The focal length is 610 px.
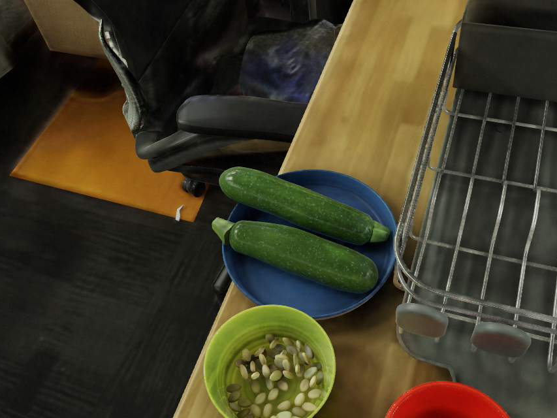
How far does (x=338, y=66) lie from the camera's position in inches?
32.67

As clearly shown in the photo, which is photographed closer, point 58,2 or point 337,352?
point 337,352

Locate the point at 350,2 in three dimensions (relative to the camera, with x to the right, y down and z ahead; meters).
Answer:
(0.183, -0.521, 1.542)

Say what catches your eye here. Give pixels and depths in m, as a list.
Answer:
- small oval seed (256, 409): 0.562 m
- grey dish rack (501, 336): 0.452 m
- zucchini (305, 253): 0.611 m

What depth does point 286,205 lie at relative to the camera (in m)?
0.646

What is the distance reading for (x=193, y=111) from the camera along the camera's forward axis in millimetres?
948

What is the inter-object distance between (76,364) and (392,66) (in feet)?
3.451

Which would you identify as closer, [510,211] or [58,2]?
[510,211]

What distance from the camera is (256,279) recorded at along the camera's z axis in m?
0.648

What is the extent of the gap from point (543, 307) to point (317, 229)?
0.228 meters

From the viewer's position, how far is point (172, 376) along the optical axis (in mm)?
1396

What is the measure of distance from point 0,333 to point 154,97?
0.805 metres

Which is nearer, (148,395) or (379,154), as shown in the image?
(379,154)

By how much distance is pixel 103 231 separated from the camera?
1.661m

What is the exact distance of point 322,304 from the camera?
2.044ft

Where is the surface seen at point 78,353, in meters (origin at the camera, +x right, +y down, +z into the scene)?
(-0.485, 0.348, 1.457)

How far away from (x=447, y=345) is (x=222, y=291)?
2.873 feet

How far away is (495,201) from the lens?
0.636m
